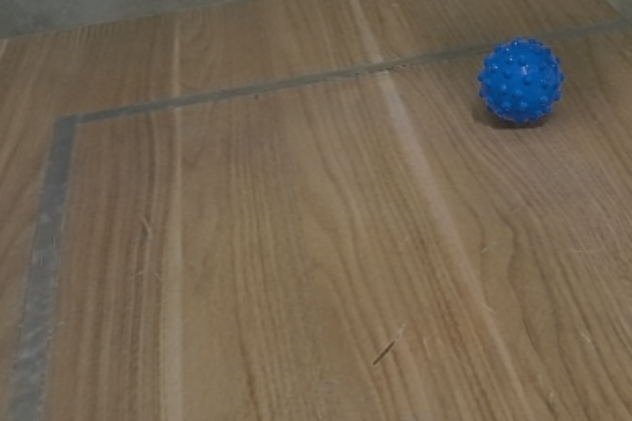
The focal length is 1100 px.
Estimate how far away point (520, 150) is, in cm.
77.3
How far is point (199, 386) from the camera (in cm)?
59.1
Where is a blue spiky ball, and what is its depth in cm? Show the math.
Position in the image: (530, 69)
Endpoints: (511, 120), (529, 39)
Size in the image = √((529 − 511)² + (120 − 39)²) = 83 px
Actual size ≈ 5.9 cm
Depth = focal length × actual size ÷ size in the image = 1100 × 5.9 ÷ 83 = 78.2 cm
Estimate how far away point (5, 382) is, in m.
0.61
